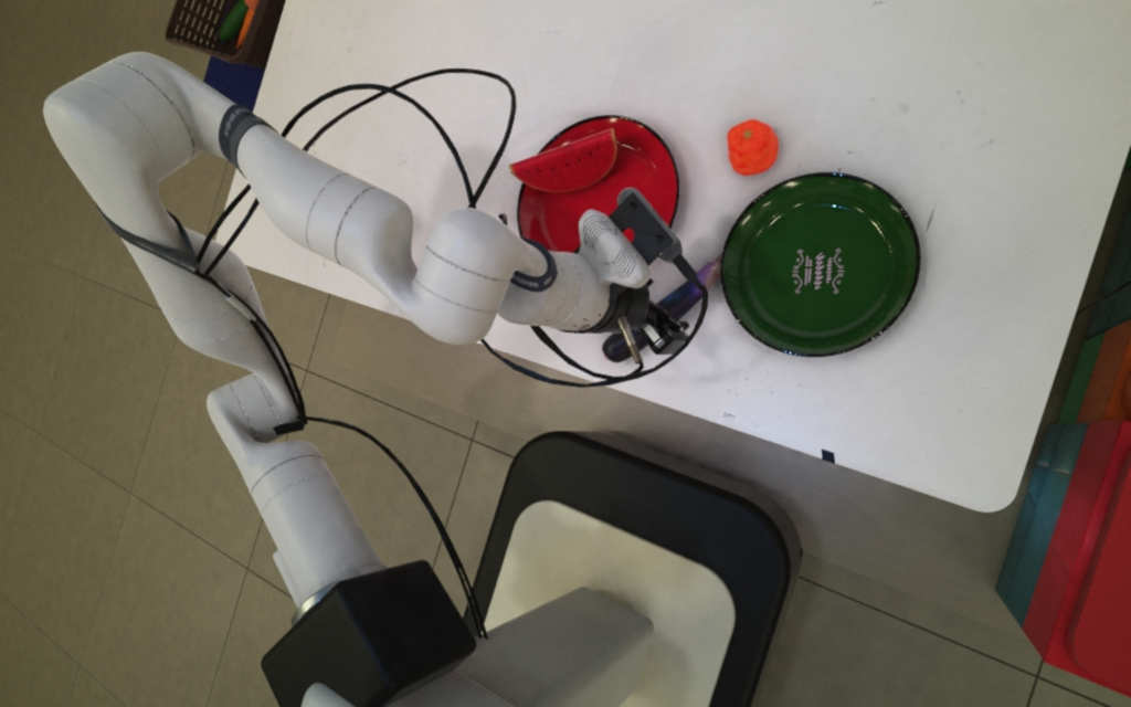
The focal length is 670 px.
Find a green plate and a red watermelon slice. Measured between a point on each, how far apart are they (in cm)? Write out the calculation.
Green plate: pixel (828, 285), depth: about 81.6 cm
Red watermelon slice: pixel (547, 169), depth: about 92.9 cm
Offset in the image plane: about 38.6 cm
Depth offset = 92.9 - 81.6 = 11.3 cm
Straight-line distance = sqrt(offset in the image plane^2 + depth offset^2) = sqrt(38.6^2 + 11.3^2) = 40.2 cm
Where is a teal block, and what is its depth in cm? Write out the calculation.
Pixel: (1052, 488)
Edge pixels: (1012, 617), (1076, 423)
Size in the image = sqrt((1076 - 1012)^2 + (617 - 423)^2) = 204 px
True size: about 30.0 cm
Depth = focal length * true size / size in the image = 670 * 30.0 / 204 = 98.5 cm
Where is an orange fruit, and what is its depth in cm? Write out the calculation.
Pixel: (752, 141)
Edge pixels: (752, 119), (752, 175)
Size in the image = 175 - 119 = 56 px
True size: about 6.9 cm
Depth = focal length * true size / size in the image = 670 * 6.9 / 56 = 82.6 cm
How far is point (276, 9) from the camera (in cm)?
135.2
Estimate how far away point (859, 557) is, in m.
1.26
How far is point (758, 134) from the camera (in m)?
0.83
